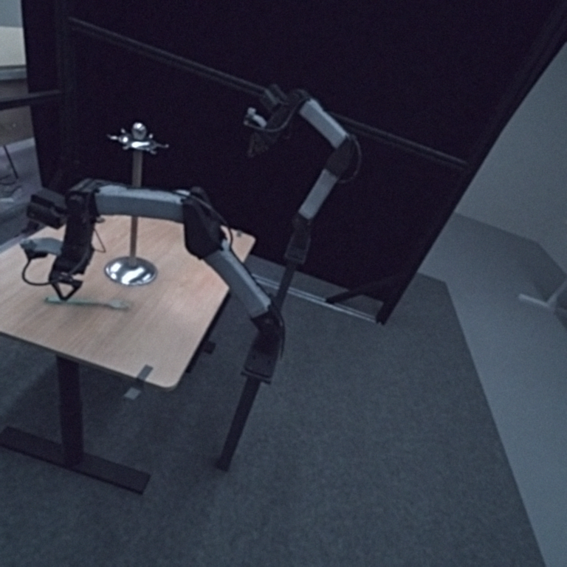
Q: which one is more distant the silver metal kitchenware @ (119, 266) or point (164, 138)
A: Point (164, 138).
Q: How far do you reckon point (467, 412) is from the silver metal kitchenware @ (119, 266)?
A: 1.82 m.
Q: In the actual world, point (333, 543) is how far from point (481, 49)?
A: 2.09 m.
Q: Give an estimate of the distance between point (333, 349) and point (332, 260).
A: 0.67 m.
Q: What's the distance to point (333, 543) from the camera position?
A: 1.25 m.
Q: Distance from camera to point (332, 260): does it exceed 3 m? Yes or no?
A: No.
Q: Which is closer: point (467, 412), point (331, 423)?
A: Point (331, 423).
